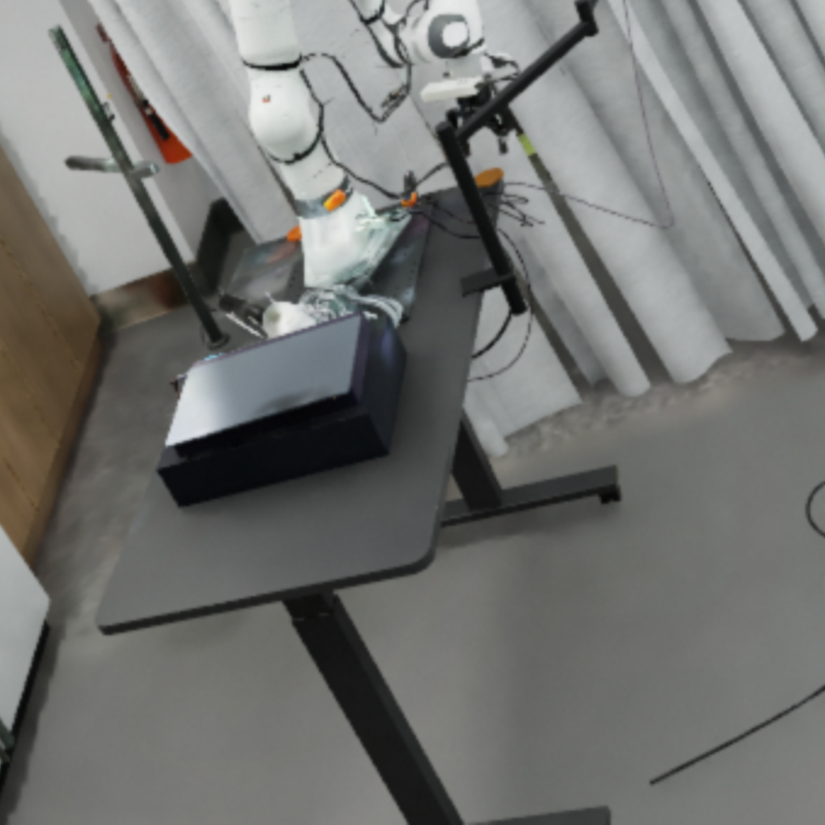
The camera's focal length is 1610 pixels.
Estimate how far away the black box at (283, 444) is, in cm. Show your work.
Real size ≈ 46.4 cm
Edges: (182, 508), (406, 369)
Size in the image = sqrt((406 - 182)^2 + (508 - 369)^2) = 264 px
Depth = focal length * real size / size in the image = 1610 * 46.4 / 264 = 283.0 cm
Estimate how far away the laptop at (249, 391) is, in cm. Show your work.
Real size ≈ 35.1 cm
Edges: (175, 415), (366, 355)
Size in the image = sqrt((366 - 175)^2 + (415 - 355)^2) = 200 px
Depth = focal length * real size / size in the image = 1610 * 35.1 / 200 = 282.6 cm
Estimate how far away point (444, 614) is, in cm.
363.6
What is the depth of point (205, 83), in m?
3.716
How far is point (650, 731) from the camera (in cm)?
311.4
